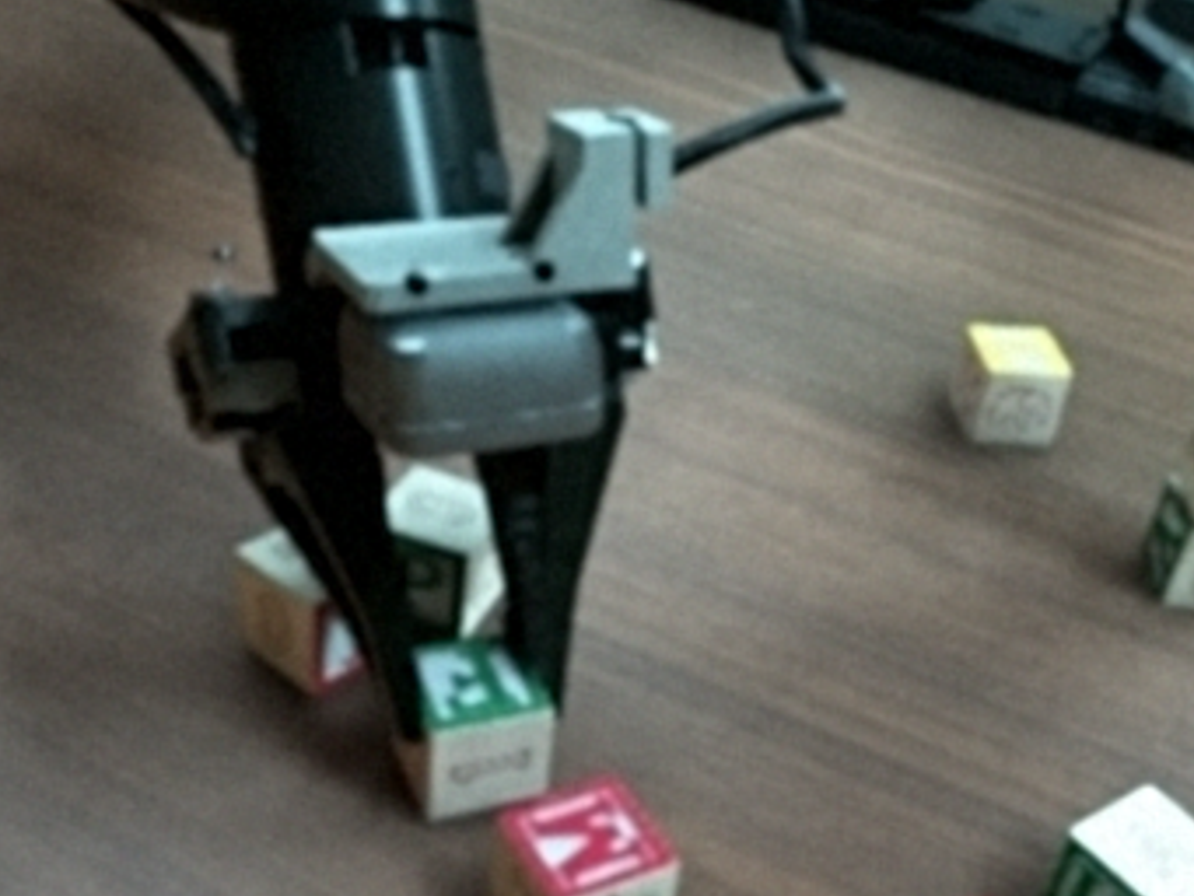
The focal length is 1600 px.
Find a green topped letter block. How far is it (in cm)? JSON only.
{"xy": [484, 719], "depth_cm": 37.2}
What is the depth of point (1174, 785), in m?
0.45
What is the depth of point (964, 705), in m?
0.46
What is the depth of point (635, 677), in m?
0.44
